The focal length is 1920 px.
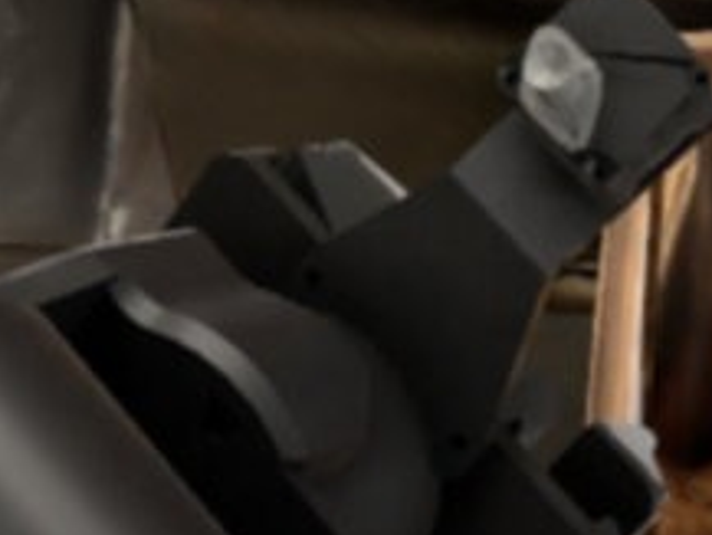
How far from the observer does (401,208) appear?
1.084ft

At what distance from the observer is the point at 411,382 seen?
334 millimetres

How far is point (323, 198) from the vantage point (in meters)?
0.362

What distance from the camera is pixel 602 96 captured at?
0.981 ft

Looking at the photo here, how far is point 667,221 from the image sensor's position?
1.711ft

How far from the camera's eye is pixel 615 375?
48.7 cm

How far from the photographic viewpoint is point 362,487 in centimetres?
31.5
